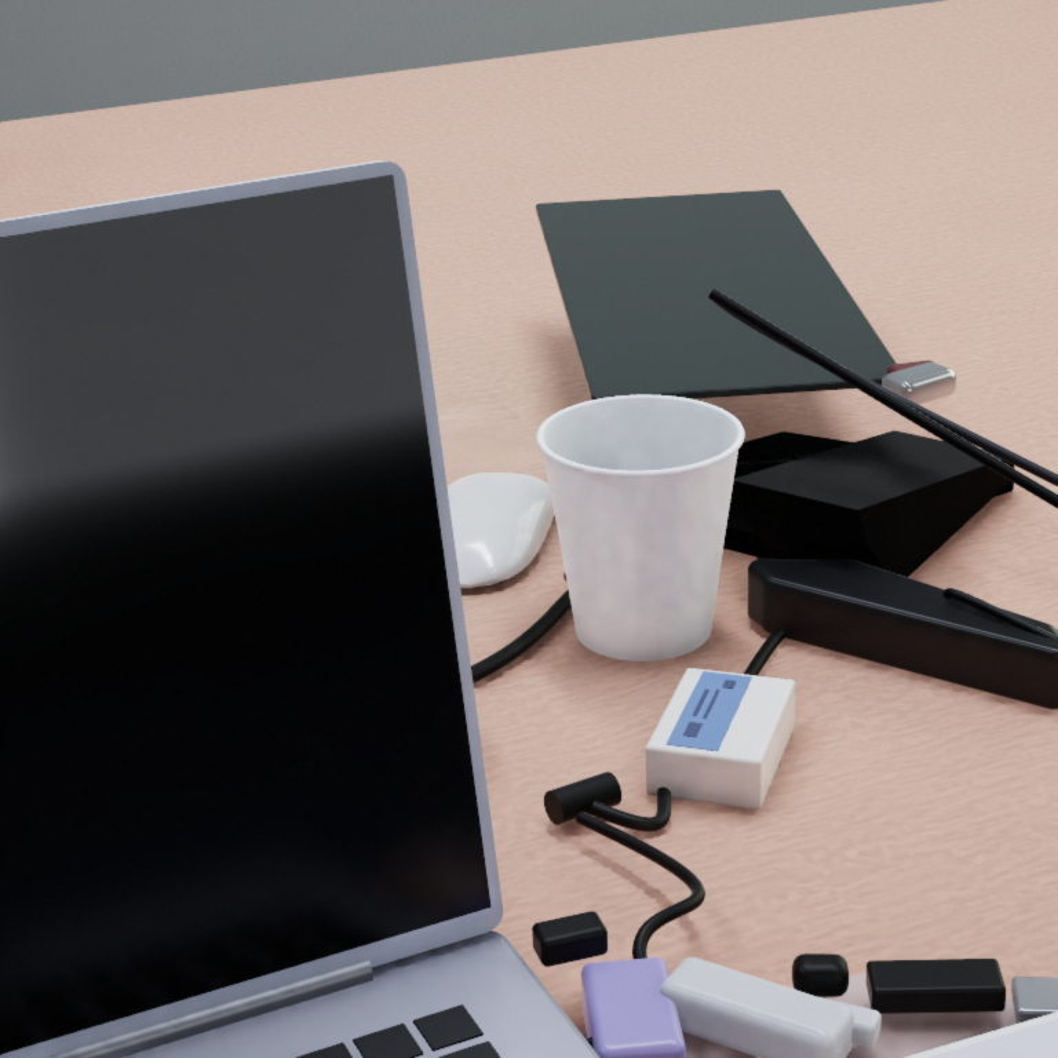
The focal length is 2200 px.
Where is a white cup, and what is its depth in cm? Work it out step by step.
Location: (635, 577)
Endpoints: (631, 395), (685, 654)
Size in pixels = √((685 - 631)² + (654 - 395)²) = 265 px
Real size ≈ 11.0 cm
Depth = focal length × real size / size in pixels = 2200 × 11.0 / 265 = 91.3 cm
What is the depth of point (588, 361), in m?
0.987
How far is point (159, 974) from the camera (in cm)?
63.1
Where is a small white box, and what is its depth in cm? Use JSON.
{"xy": [737, 759], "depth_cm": 77.0}
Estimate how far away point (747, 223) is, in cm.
116.9
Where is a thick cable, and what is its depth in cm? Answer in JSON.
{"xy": [542, 630], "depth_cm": 89.7}
